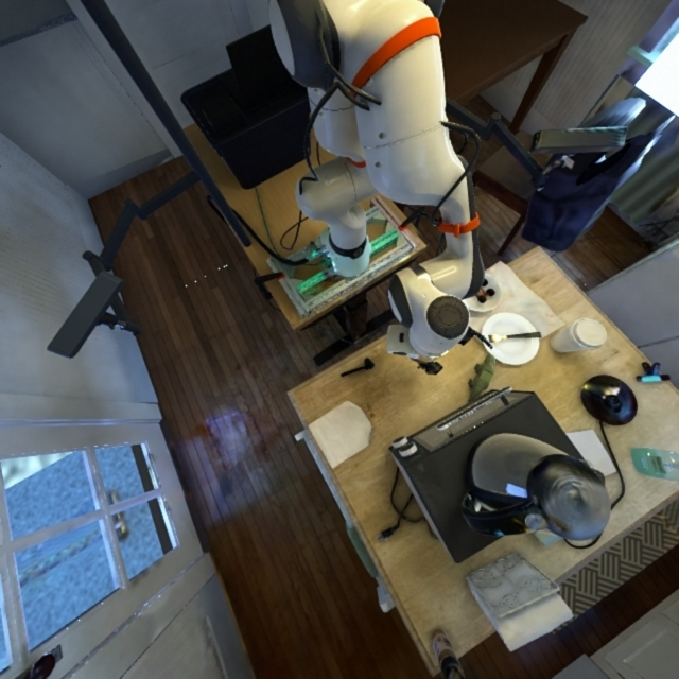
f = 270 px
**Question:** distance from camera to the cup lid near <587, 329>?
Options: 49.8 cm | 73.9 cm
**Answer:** 73.9 cm

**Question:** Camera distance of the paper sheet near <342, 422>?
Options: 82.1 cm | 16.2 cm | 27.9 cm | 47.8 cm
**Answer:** 82.1 cm

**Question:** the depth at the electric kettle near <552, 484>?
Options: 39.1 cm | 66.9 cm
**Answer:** 39.1 cm

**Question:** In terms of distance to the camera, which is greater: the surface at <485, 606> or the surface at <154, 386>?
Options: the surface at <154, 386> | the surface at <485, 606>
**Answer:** the surface at <154, 386>

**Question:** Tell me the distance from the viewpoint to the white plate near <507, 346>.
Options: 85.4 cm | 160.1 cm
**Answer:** 85.4 cm

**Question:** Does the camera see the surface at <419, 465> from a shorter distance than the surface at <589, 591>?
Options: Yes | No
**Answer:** Yes

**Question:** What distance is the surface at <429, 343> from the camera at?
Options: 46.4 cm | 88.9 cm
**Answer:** 46.4 cm

